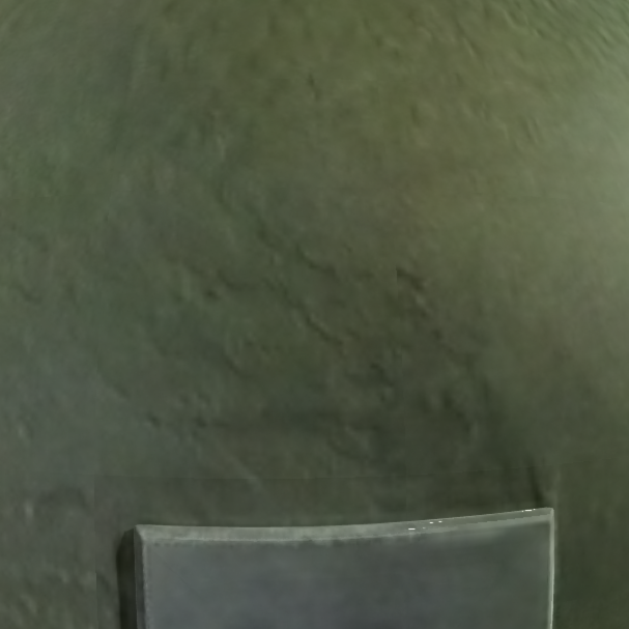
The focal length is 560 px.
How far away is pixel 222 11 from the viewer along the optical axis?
0.193 metres

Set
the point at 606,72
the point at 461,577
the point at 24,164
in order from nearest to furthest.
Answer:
1. the point at 461,577
2. the point at 24,164
3. the point at 606,72

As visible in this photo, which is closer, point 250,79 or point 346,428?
point 346,428

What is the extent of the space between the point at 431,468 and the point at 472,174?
97 millimetres

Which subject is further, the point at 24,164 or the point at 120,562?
the point at 24,164

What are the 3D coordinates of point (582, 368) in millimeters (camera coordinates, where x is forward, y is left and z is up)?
(166, -87, -17)

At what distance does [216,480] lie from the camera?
5.92 inches

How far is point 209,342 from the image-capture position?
0.525ft

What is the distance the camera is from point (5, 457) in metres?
0.146

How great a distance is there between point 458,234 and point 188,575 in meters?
0.131

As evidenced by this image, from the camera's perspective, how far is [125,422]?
0.500ft

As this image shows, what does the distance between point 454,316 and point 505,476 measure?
0.167ft

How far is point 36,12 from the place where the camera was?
0.190 metres

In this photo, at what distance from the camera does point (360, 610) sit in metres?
0.138

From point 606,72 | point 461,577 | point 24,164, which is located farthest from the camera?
point 606,72

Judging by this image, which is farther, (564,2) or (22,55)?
(564,2)

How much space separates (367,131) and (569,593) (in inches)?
6.50

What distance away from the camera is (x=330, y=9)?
7.71 inches

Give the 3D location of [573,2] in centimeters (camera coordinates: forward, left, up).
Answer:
(21.0, -12.1, 14.4)

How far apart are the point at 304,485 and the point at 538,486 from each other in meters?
0.072

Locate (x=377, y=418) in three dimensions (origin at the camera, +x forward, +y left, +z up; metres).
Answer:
(0.158, -0.018, -0.030)

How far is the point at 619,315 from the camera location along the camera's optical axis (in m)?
0.172

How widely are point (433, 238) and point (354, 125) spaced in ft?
0.155
